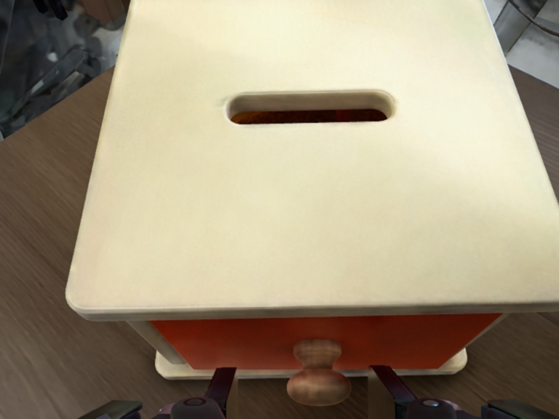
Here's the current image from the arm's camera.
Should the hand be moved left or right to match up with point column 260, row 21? Left for point column 260, row 21.
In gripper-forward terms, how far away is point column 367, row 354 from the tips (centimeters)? 2.4 centimeters along the approach axis.
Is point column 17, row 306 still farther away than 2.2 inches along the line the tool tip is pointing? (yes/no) yes
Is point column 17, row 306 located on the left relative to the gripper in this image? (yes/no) yes
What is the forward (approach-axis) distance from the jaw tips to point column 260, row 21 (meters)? Something like 0.014 meters.
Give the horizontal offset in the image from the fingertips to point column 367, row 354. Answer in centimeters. My estimate is 2.7 centimeters to the right.
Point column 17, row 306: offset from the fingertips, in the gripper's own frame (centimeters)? Move the gripper 14.8 centimeters to the left, 2.0 centimeters up and 7.9 centimeters forward.
